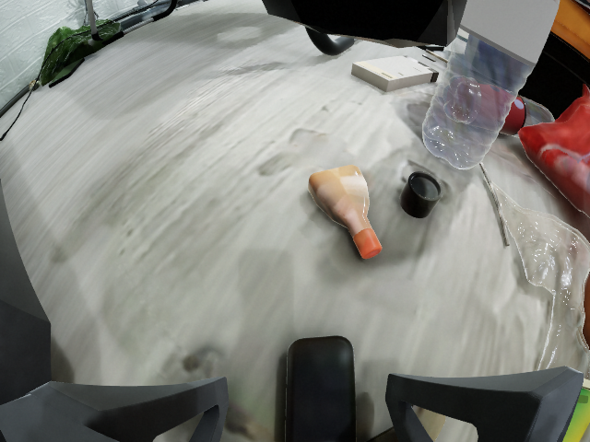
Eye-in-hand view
In 3D, how far are the fingertips from pixel (222, 341)? Measure in millimeters.
49 mm

Give me the side offset to the small white carton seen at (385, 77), measured from the fingertips. Measure in millimeters.
89 mm right

Is the separation between the small orange bottle seen at (325, 186) and the tool tip below 50 mm? (Y/N)
N

I need the distance between the fingertips and the small black cap seen at (412, 195). Measure in millimeters.
120 mm

I need to know whether pixel (79, 263) is less than 400 mm from the hand's fingertips. (Y/N)
Y

Distance from the end of the fingers to the crumpled clear film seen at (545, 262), please. Measure in millimeters.
169 mm

